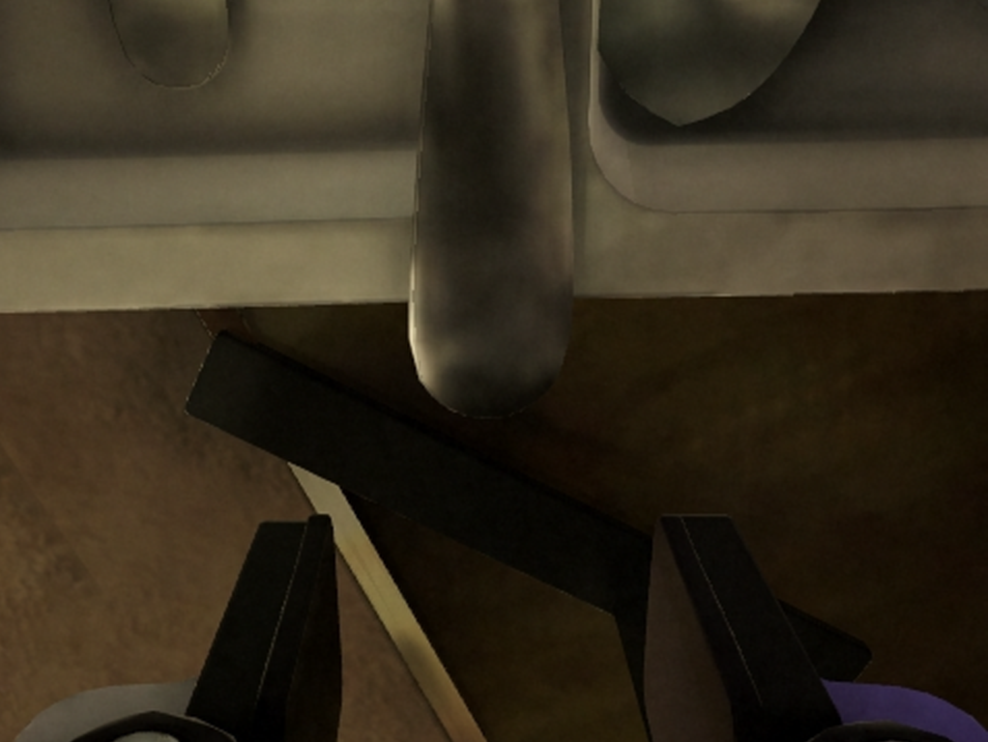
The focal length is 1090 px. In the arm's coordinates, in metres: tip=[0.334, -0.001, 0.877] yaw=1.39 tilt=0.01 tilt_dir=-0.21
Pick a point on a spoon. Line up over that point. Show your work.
Spoon: at (473, 125)
Spot straight below the gripper: (462, 109)
Error right in the picture ≈ -0.002 m
Error up in the picture ≈ 0.043 m
Picture right, in the arm's axes = (cos(yaw), sin(yaw)) = (cos(1.39), sin(1.39)) = (0.180, 0.984)
Picture up, in the arm's axes = (-sin(yaw), cos(yaw)) = (-0.984, 0.180)
Move = error right × picture right + error up × picture up = -0.002 × (0.180, 0.984) + 0.043 × (-0.984, 0.180) = (-0.043, 0.006) m
New position = tip + move = (0.334, -0.001) + (-0.043, 0.006) = (0.291, 0.005) m
Distance to move = √((-0.043)² + 0.006²) = 0.043 m
Already lined up (within 0.02 m)? 0.043 ≥ 0.02, so no
